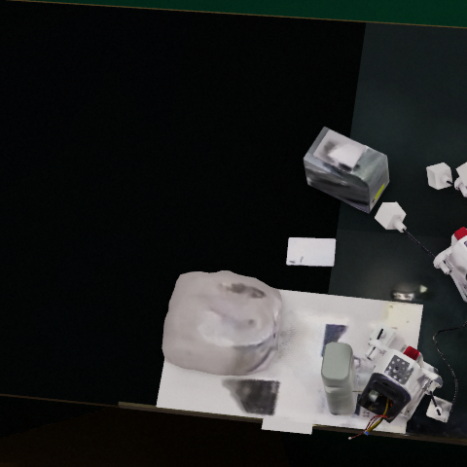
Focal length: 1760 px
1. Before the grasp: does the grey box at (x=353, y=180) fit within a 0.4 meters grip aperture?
Yes
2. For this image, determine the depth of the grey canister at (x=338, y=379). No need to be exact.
4.2 meters
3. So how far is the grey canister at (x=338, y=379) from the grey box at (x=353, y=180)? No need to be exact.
0.6 meters
